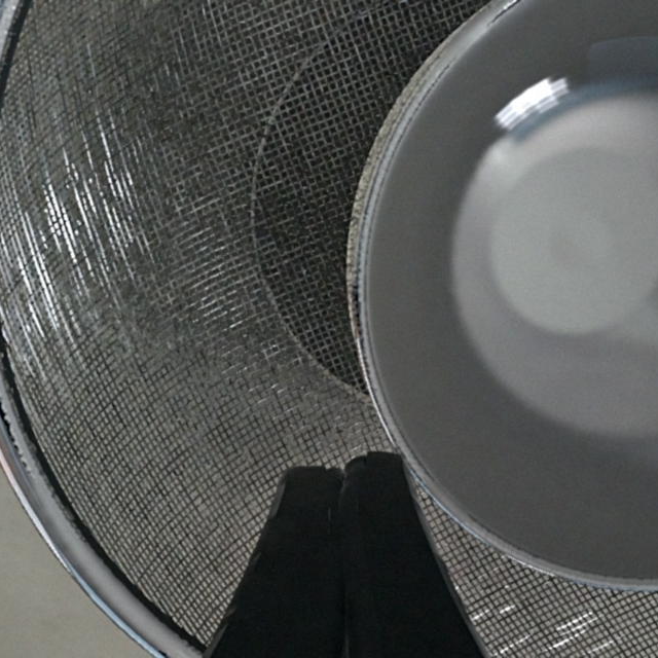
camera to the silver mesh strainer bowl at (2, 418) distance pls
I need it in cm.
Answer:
15.9 centimeters
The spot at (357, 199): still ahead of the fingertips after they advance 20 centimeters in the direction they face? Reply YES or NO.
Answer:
NO
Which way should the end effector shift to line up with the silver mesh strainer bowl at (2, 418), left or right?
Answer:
Left
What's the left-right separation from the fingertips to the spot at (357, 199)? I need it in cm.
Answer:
Right by 0.3 centimeters
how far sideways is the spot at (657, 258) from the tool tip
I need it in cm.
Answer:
Right by 8.1 centimeters
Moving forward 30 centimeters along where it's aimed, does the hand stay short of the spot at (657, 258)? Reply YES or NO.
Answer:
NO
